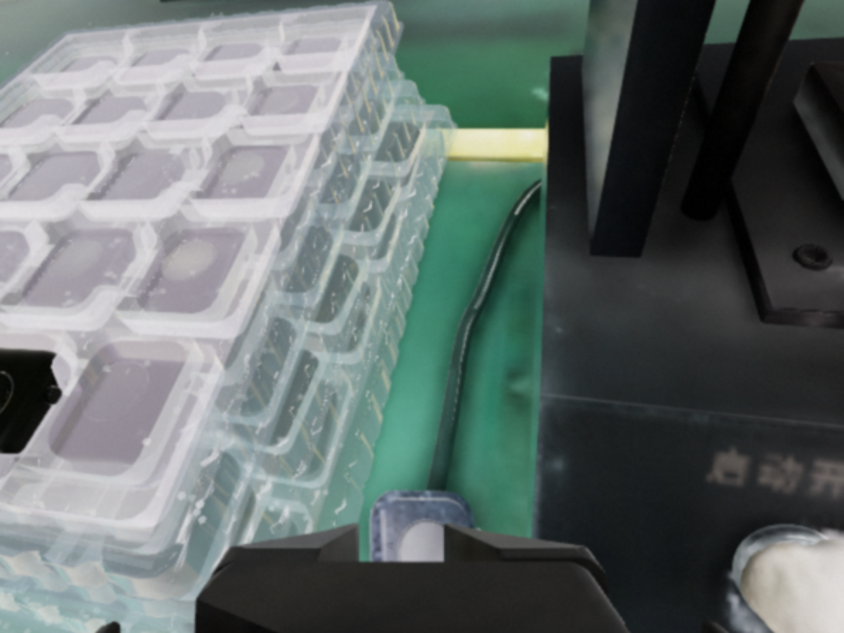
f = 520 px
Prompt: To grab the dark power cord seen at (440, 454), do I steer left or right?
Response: Right

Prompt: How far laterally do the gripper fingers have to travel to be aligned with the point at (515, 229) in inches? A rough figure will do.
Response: Right by 3 inches

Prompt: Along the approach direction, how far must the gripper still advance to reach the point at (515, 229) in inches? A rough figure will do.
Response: 5 inches

